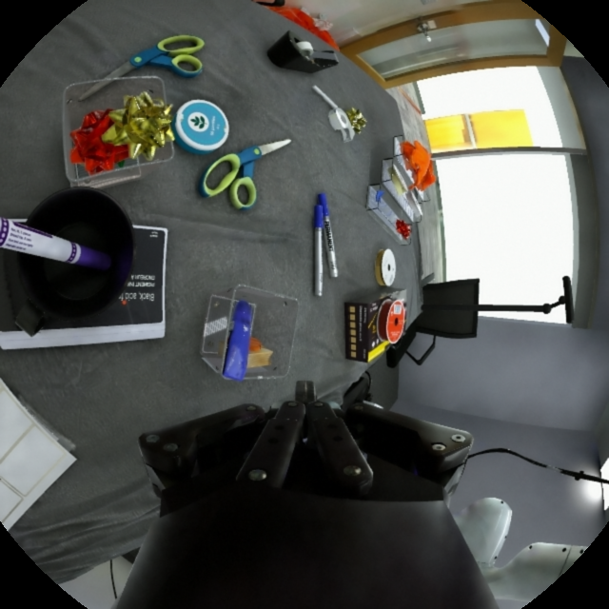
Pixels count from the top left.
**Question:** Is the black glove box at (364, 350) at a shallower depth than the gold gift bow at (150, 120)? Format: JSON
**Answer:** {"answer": false}

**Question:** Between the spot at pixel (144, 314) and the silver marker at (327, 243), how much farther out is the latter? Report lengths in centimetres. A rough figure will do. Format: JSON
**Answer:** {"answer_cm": 24}

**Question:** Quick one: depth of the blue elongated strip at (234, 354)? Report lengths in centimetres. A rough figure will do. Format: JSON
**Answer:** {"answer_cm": 26}

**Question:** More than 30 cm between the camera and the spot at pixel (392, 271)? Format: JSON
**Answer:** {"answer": true}

